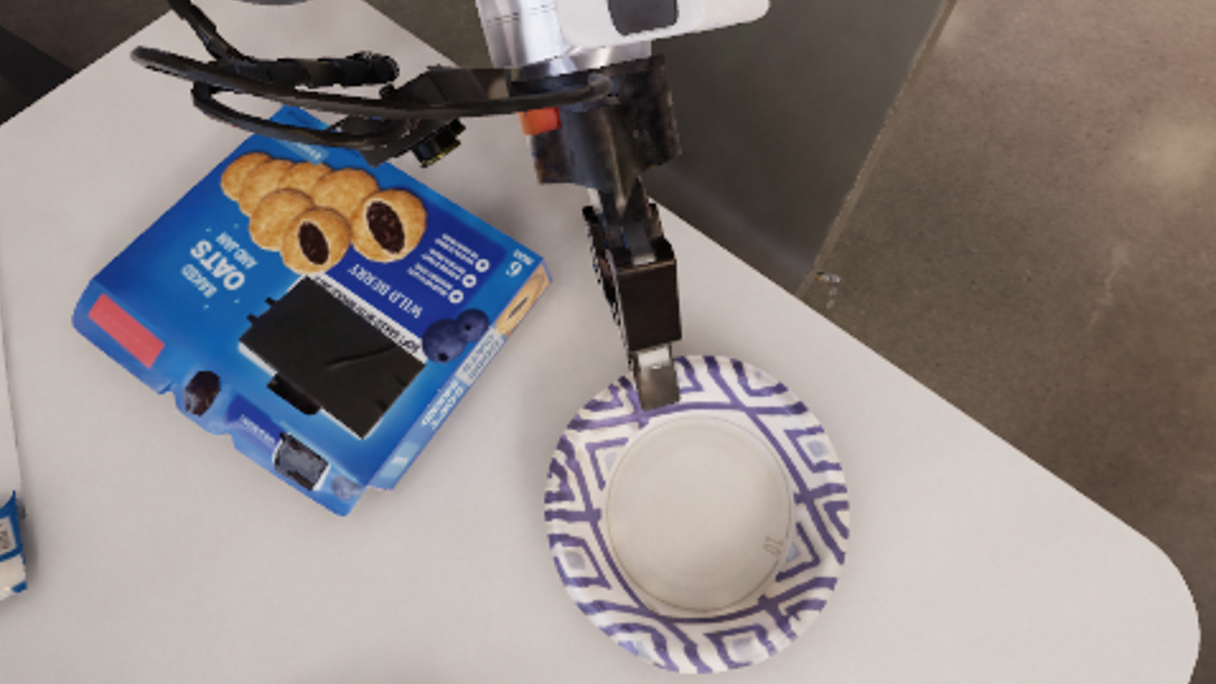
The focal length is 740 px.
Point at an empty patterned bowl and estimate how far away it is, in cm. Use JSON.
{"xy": [655, 517], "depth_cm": 39.9}
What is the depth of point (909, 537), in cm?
40.2
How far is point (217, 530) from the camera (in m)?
0.387
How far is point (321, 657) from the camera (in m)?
0.364
